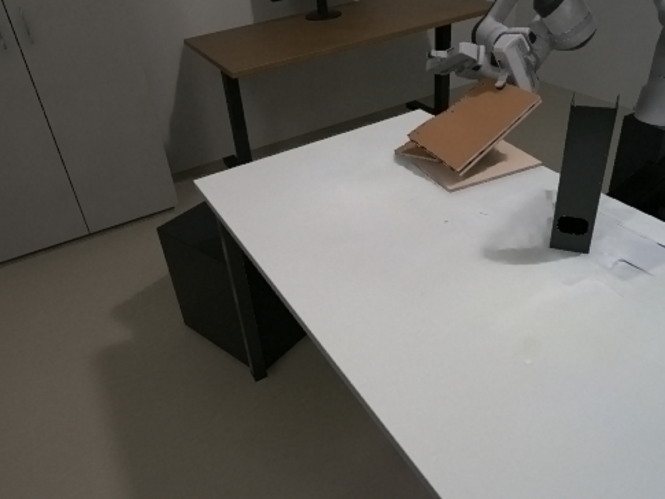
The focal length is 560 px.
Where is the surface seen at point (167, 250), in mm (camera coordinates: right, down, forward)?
(-566, 2, 1909)

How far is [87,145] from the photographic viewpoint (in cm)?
245.3

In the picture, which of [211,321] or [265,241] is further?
[211,321]

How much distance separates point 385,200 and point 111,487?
113.0 centimetres

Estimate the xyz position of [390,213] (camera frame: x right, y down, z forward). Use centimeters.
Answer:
(13.2, -8.5, 129.6)

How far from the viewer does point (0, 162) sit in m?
2.313

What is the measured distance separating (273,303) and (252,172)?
0.498 metres

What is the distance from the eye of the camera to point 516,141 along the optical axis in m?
3.178

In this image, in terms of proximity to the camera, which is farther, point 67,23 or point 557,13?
point 67,23

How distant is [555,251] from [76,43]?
2.044 meters

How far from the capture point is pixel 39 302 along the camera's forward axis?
2330mm

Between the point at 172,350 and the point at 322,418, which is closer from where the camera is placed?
the point at 322,418

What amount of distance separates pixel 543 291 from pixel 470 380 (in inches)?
10.25

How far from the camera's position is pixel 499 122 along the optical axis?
1349 millimetres

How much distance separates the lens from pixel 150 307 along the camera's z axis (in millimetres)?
2246

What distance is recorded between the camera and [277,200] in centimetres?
138.5

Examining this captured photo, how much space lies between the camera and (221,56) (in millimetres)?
2522

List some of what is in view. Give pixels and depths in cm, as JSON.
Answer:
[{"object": "spiral notebook", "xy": [499, 107], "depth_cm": 137.9}, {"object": "black book holder", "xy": [587, 170], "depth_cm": 102.0}]
